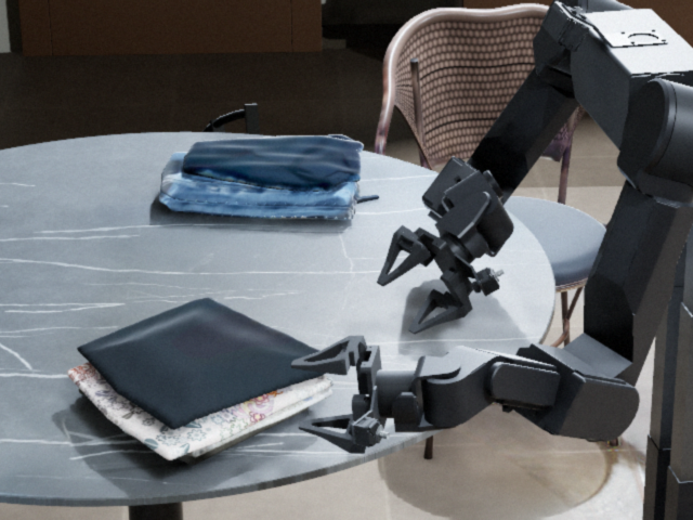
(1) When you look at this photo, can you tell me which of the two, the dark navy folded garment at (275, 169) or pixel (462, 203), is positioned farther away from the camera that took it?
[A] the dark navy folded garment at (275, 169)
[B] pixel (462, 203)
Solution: [A]
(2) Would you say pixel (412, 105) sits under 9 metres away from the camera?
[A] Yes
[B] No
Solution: [A]
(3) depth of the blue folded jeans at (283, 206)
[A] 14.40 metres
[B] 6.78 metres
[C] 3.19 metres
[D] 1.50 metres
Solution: [C]
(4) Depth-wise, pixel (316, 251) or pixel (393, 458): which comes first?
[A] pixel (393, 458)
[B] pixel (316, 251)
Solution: [B]
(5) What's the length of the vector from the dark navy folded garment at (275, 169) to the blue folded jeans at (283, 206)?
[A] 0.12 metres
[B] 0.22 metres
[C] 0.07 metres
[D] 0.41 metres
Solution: [C]
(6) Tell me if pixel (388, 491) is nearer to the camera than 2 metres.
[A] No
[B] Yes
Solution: [A]
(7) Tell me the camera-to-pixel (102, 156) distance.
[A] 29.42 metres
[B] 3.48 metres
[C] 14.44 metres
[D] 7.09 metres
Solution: [B]
